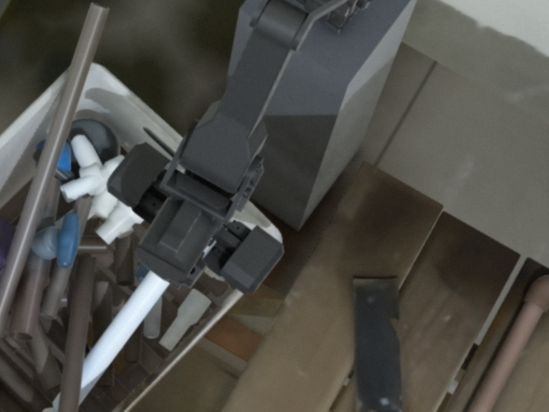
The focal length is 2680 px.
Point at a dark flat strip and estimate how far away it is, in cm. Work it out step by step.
Pixel: (386, 387)
Opposite edges: (354, 345), (399, 345)
Apparent size = 399 - 354 = 45 px
Actual size: about 4.6 cm
Distance = focal length * actual size / apparent size = 2680 * 4.6 / 45 = 274.0 cm
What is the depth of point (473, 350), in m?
2.753
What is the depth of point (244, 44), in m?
2.924
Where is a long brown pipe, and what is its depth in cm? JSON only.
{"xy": [28, 226], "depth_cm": 284.1}
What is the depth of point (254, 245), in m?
2.704
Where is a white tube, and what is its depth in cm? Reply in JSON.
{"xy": [95, 369], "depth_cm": 283.5}
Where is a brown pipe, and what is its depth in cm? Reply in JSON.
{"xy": [79, 322], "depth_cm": 284.7}
